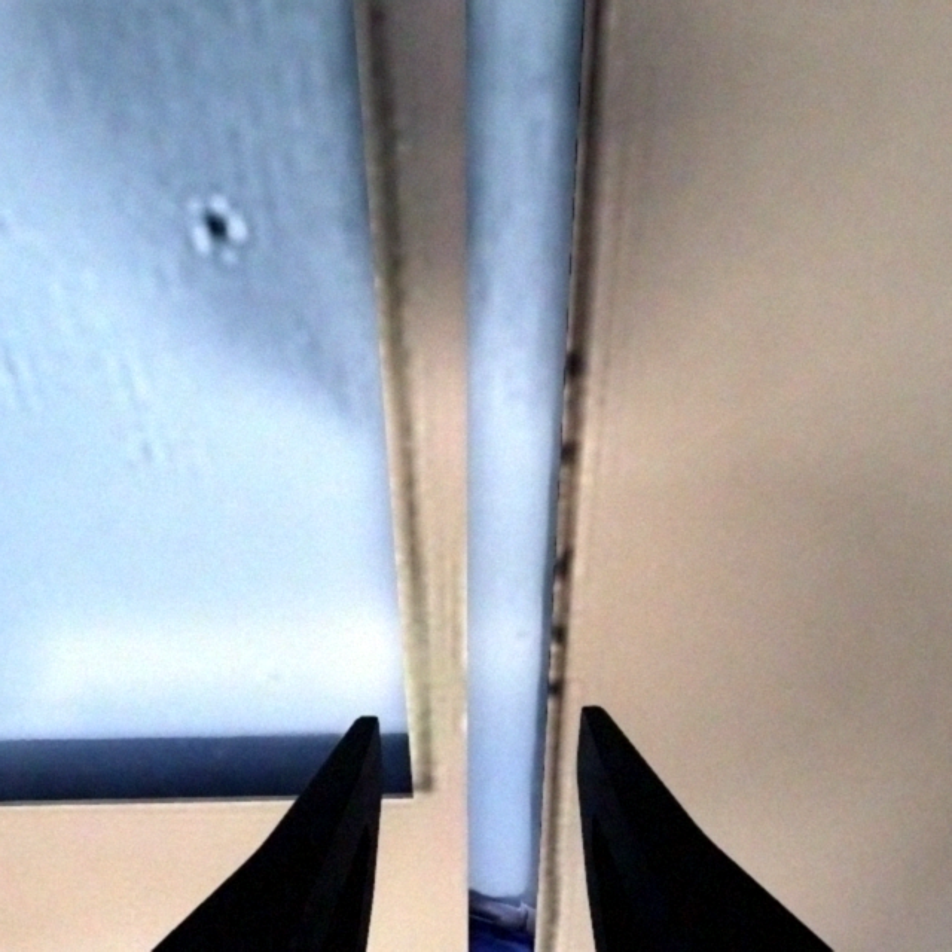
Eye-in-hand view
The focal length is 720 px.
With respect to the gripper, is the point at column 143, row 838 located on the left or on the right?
left

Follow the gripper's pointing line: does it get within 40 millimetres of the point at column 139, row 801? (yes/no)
no

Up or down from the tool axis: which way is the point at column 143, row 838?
down

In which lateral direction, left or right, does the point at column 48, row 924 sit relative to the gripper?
left

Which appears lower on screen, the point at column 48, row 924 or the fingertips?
the point at column 48, row 924

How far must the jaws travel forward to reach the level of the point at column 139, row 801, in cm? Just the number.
4.1

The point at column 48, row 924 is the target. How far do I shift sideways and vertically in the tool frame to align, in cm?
left by 11.8 and down by 11.1

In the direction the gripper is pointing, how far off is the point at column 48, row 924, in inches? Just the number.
1.5

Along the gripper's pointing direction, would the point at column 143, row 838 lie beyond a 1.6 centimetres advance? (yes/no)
yes

